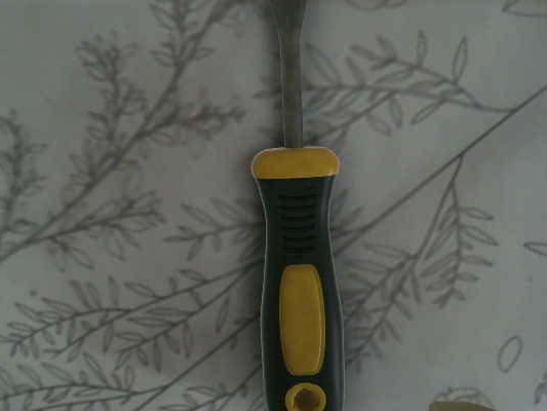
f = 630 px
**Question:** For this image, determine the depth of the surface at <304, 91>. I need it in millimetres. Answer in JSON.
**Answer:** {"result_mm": 130}

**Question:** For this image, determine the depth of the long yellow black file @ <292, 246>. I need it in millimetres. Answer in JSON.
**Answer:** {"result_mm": 123}

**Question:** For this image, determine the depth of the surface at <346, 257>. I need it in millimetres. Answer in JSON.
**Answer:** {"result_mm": 136}

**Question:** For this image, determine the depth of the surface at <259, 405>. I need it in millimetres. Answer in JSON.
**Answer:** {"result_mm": 142}

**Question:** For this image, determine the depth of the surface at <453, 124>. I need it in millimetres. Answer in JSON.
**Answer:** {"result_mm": 131}

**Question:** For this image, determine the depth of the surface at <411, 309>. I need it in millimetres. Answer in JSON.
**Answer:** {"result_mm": 139}

